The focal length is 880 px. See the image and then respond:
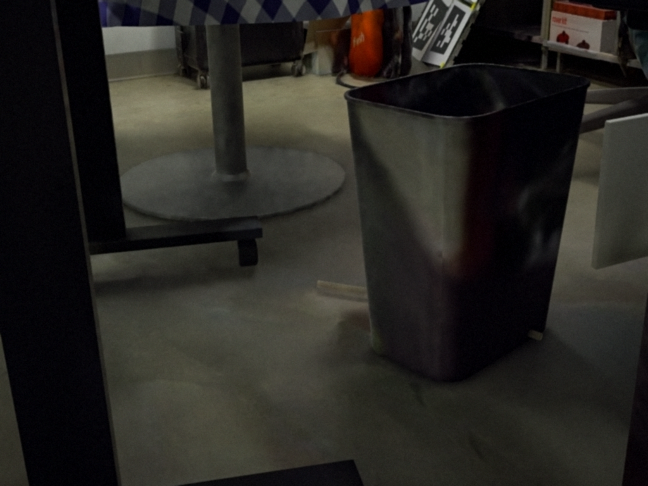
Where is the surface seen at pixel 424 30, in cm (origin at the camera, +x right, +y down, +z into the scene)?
(40.4, -85.6, 355.4)

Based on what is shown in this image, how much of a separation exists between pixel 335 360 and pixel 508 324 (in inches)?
10.61

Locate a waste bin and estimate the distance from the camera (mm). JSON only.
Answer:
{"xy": [466, 205], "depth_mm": 1168}

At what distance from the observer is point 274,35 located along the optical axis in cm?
318.6

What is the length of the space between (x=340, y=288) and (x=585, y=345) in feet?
1.406

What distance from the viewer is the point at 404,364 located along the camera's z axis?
133.9cm

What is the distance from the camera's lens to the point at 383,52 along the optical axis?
124.49 inches

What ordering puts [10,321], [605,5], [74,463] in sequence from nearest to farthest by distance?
[10,321]
[74,463]
[605,5]

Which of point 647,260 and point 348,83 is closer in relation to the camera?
point 647,260

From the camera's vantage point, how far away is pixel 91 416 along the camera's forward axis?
0.827m

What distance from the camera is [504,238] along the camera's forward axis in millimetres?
1249

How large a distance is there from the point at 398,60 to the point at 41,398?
250.6 cm

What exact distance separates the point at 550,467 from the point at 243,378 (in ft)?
1.533

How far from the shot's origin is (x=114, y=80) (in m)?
3.288

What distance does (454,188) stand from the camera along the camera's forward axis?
1156 millimetres

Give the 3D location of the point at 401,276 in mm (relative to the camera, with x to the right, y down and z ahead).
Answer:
(112, 49, 1276)

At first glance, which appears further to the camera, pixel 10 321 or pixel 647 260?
pixel 647 260

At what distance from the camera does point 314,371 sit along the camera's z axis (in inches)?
52.62
